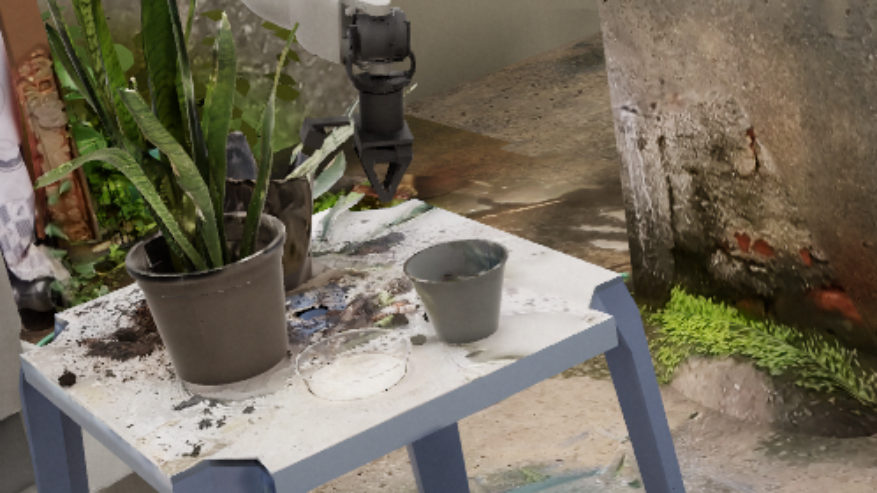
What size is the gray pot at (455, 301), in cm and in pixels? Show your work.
Real size ≈ 10.5 cm
Opposite edges: (415, 292), (501, 292)
Size in pixels = 501 − 415 = 86 px
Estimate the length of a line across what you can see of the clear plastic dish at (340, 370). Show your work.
Real size ≈ 13.4 cm
Opposite edges: (299, 376), (408, 354)
Size in pixels = √((408 − 299)² + (376 − 354)²) = 111 px
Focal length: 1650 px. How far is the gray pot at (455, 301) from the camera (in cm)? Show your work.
Depth = focal length × real size / size in pixels = 1650 × 10.5 / 86 = 201.5 cm
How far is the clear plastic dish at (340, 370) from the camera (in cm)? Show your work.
Depth = focal length × real size / size in pixels = 1650 × 13.4 / 111 = 199.2 cm
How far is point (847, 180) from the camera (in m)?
2.728
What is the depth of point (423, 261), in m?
2.066
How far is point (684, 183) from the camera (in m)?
3.104
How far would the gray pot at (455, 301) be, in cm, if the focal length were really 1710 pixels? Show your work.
Depth = focal length × real size / size in pixels = 1710 × 10.5 / 86 = 208.8 cm
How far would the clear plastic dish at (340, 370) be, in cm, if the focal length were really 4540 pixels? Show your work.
Depth = focal length × real size / size in pixels = 4540 × 13.4 / 111 = 548.1 cm
